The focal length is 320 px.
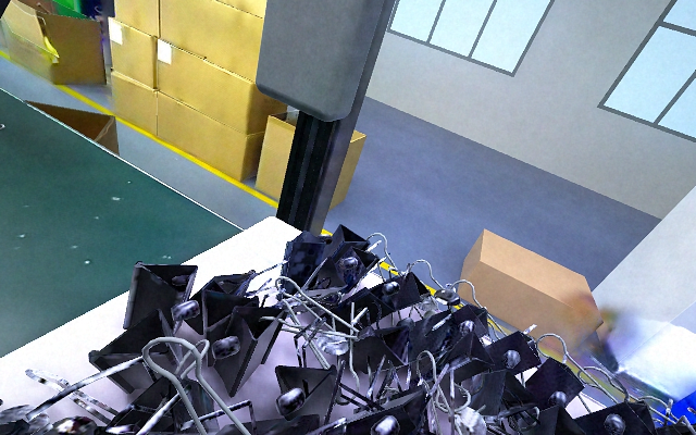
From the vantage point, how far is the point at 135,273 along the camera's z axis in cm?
17.4

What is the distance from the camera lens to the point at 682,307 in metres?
1.279

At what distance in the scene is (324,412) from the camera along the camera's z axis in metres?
0.187

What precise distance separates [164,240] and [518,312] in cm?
159.1

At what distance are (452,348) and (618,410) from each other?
109 millimetres

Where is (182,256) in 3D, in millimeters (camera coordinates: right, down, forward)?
(-152, 35, 292)

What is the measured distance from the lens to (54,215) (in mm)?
286

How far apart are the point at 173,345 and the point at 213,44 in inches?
71.64

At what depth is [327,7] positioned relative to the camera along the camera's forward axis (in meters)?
0.464

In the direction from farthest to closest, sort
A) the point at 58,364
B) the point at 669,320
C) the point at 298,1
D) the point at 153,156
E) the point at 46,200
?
1. the point at 153,156
2. the point at 669,320
3. the point at 298,1
4. the point at 46,200
5. the point at 58,364

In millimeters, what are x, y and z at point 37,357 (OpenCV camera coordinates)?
(-170, 77, 174)

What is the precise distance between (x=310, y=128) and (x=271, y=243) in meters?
0.440

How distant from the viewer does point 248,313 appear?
18.2 centimetres

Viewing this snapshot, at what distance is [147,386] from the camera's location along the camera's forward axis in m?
0.175

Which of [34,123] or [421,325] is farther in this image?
[34,123]

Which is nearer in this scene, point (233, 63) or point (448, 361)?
point (448, 361)

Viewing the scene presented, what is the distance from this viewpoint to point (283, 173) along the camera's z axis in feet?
5.708
